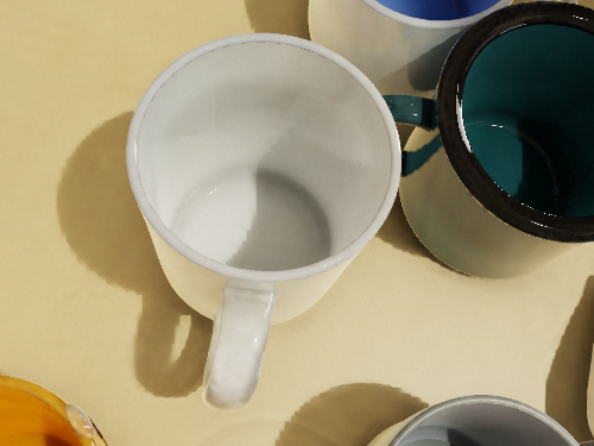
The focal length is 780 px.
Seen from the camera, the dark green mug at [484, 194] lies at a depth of 29.7 cm.
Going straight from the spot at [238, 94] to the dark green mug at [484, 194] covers 10.3 cm.
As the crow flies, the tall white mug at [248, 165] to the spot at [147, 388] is 11.5 cm.
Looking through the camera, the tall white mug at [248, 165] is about 38.1 cm away.
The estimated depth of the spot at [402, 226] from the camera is 39.0 cm.
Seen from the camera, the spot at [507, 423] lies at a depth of 30.5 cm.
